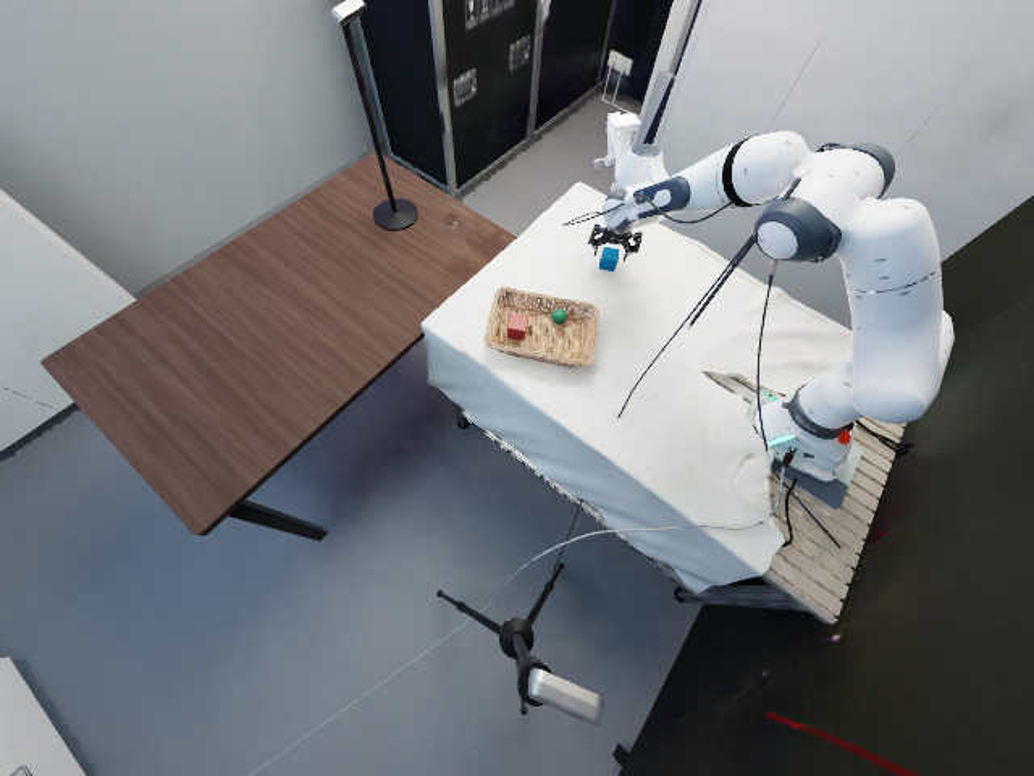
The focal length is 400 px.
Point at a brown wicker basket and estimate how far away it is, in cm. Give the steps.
Location: (575, 328)
Edge pixels: (487, 316), (597, 339)
Span in pixels = sqrt((597 - 487)**2 + (339 - 316)**2) = 112 px
Actual span ~ 30.0 cm
Distance from the camera = focal length * actual span / span in pixels = 400 * 30.0 / 112 = 107.1 cm
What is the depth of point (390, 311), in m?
1.199
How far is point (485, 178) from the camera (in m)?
2.564
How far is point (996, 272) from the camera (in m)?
1.149
